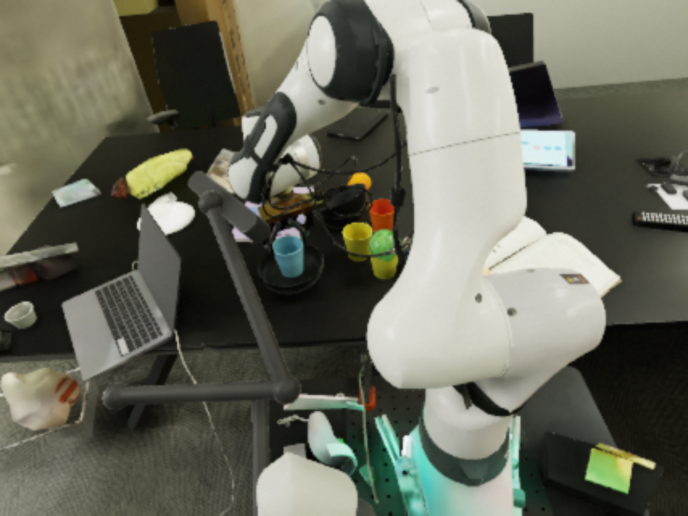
1. From the viewpoint of this shot, is the blue cup at pixel [284, 245] under 0.52 meters away? Yes or no?
no
2. Which is nearer to us in this shot, the white curved gadget at pixel [323, 447] or the open laptop at pixel [145, 320]?
the white curved gadget
3. Checking: how far is point [158, 453] from my camera right now?
1.60 meters
4. Estimate how far the blue cup at pixel [284, 245] lies from the open laptop at pixel [145, 320] in the physical scene.
0.38 meters
5. Depth-wise, which is further back, point [651, 423] or point [553, 465]?
point [651, 423]
6. how far point [553, 465] from point [279, 316]
0.63 meters
7. How far is point [656, 391] from me, looking through this camera?
1.66 meters
8. What's the depth to point [142, 466]?
1.56 meters
